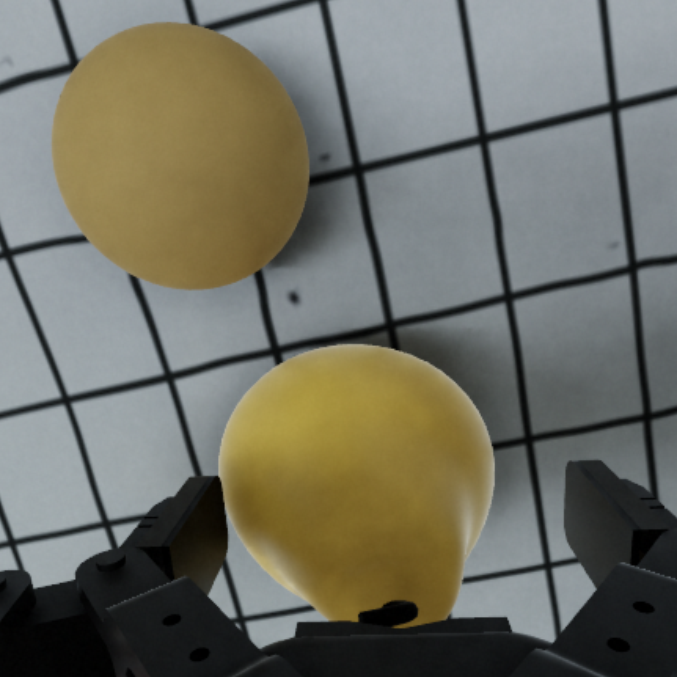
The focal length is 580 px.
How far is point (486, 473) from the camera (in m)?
0.146
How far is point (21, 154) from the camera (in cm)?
17.1
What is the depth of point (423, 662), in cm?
7.6
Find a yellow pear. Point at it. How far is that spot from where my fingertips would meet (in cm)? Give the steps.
Where the fingertips would meet: at (391, 494), depth ≈ 15.1 cm
Yellow pear: at (351, 486), depth ≈ 12.0 cm
Forward = object depth - fingertip depth = 12.0 - 15.1 = -3.1 cm
Right of the fingertips ≈ -1.1 cm
Down from the fingertips ≈ -0.7 cm
Total distance = sqrt(forward^2 + right^2 + down^2) = sqrt((-3.1)^2 + (-1.1)^2 + (-0.7)^2) = 3.4 cm
